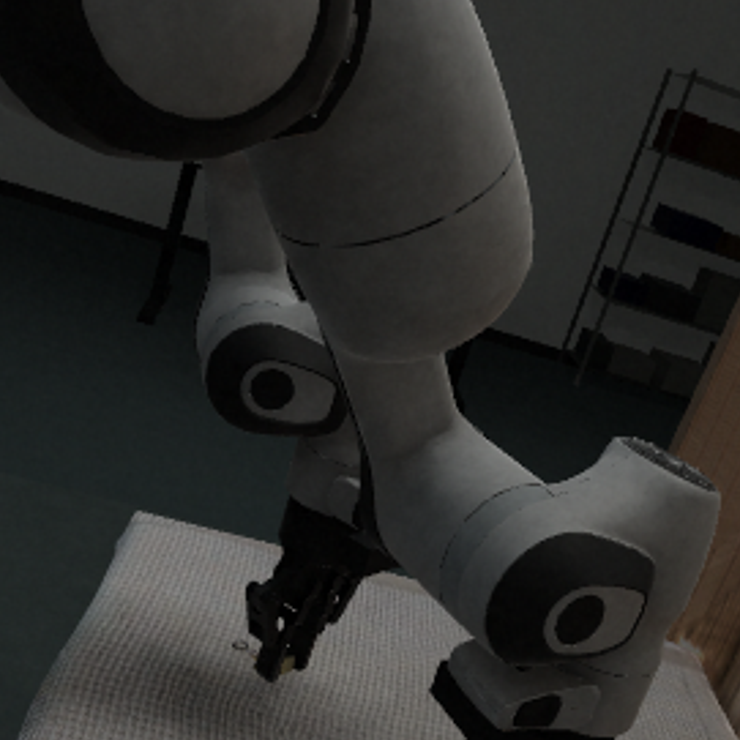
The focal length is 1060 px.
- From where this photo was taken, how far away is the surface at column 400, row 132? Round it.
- About 39 centimetres.
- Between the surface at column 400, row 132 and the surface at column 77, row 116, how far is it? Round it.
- I get 14 centimetres.
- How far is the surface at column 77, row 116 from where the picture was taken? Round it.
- The depth is 29 centimetres.
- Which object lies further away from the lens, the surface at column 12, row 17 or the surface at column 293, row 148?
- The more distant is the surface at column 293, row 148.
